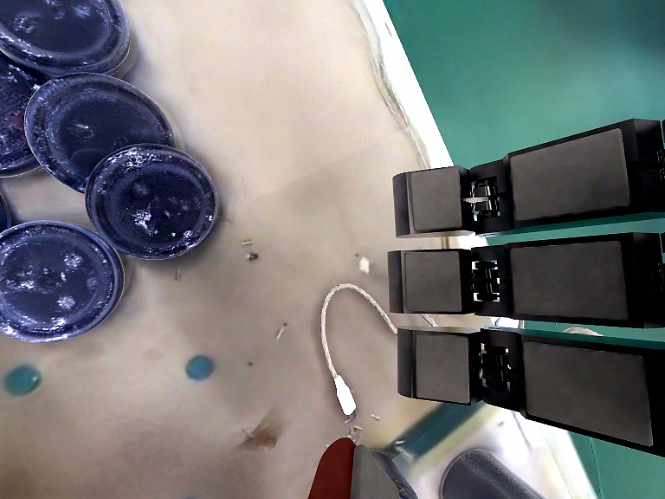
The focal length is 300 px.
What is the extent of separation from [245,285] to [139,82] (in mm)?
144

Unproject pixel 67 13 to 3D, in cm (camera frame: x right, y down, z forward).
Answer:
(-13.7, -12.3, 15.7)

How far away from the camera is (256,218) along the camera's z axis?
211mm

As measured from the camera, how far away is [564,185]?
4.25 inches

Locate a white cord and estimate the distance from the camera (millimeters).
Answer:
(359,289), 229 millimeters

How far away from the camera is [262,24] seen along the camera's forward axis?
0.211m

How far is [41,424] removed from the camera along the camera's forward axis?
17.6 cm

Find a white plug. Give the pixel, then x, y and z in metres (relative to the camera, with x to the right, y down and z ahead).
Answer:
[347,396], at (0.011, 0.108, 0.222)

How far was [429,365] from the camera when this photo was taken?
12.6cm

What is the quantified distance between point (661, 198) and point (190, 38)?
0.832ft

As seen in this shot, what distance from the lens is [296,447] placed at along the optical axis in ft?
0.721

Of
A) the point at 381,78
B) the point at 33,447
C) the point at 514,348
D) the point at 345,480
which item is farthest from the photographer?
the point at 381,78

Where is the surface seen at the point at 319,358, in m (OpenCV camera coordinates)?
(-0.009, 0.081, 0.225)

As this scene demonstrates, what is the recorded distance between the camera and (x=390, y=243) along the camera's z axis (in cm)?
24.1

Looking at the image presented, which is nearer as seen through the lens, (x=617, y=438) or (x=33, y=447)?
(x=617, y=438)

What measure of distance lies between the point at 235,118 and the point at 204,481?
245mm

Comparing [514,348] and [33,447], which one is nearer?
[514,348]

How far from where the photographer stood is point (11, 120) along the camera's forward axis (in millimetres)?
154

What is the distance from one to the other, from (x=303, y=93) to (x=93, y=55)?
122 millimetres
